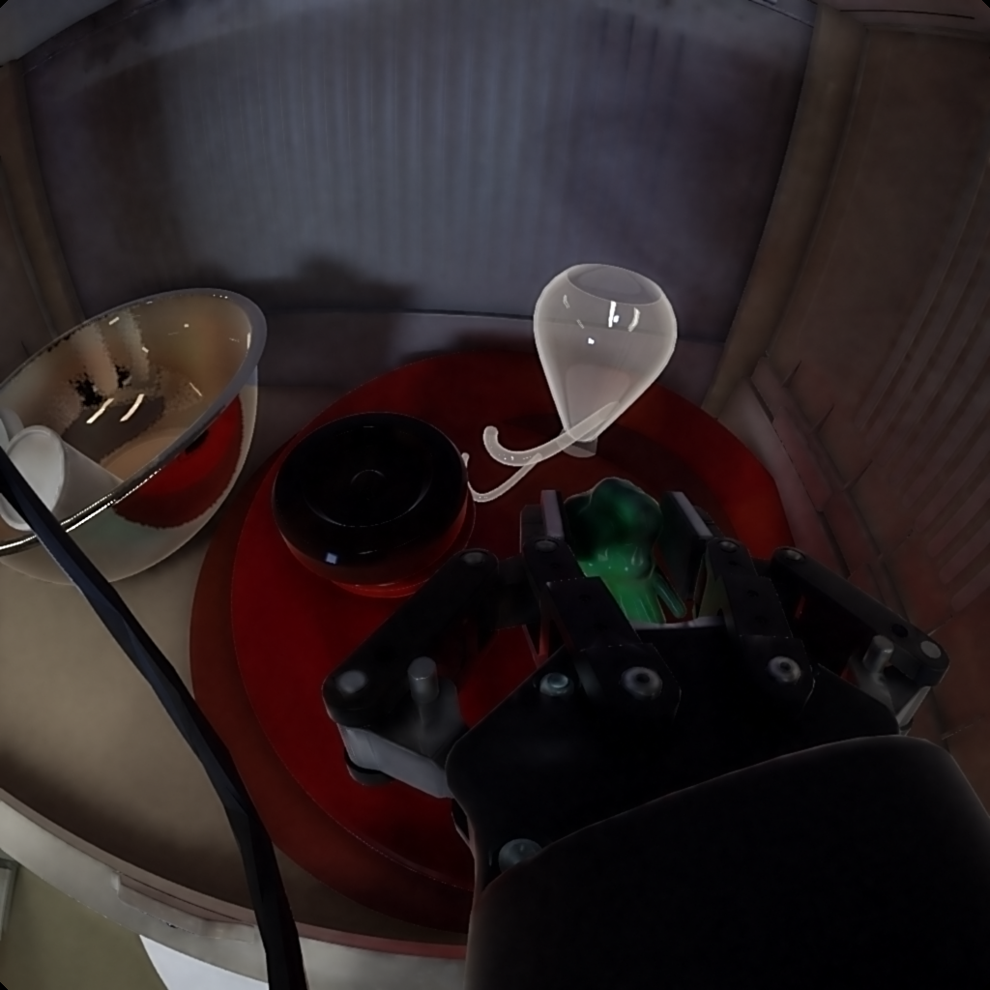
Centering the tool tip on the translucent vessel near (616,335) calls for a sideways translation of 4 millimeters to the right.
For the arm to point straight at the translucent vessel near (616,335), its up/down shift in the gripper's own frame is 62 millimeters up.
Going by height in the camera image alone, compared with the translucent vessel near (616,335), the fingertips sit lower.
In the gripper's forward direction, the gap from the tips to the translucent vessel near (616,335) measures 28 millimeters.
